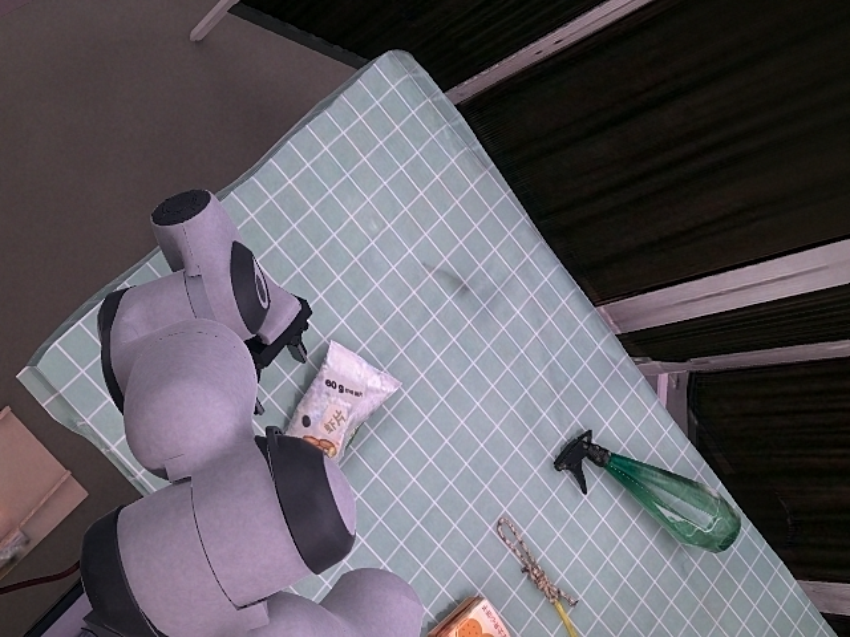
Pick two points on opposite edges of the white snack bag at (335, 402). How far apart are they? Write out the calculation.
True span ≈ 8.9 cm
Endpoints: (309, 387), (366, 420)
Span in the image = √((366 - 309)² + (420 - 387)²) = 66 px
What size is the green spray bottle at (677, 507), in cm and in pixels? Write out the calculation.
True span ≈ 19.9 cm
Endpoints: (621, 486), (739, 531)
Span in the image = √((739 - 621)² + (531 - 486)²) = 126 px
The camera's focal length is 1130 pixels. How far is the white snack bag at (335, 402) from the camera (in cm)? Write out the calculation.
Distance = focal length · true span / span in the image = 1130 · 8.9 / 66 = 152.4 cm
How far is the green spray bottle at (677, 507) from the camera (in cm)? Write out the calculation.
Distance = focal length · true span / span in the image = 1130 · 19.9 / 126 = 178.5 cm
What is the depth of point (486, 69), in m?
2.20
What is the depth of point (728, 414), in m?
2.54
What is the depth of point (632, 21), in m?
1.89
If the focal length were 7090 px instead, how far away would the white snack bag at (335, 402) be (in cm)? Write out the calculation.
Distance = focal length · true span / span in the image = 7090 · 8.9 / 66 = 956.1 cm
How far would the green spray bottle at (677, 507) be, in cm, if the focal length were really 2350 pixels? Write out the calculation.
Distance = focal length · true span / span in the image = 2350 · 19.9 / 126 = 371.2 cm
